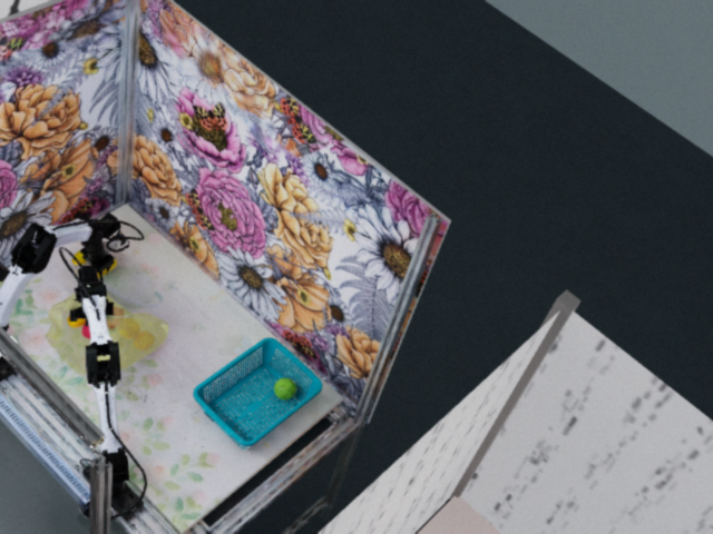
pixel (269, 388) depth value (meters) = 3.18
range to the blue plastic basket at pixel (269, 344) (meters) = 3.19
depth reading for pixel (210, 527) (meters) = 2.86
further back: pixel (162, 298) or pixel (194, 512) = pixel (162, 298)
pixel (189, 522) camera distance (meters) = 2.84
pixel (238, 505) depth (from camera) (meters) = 2.96
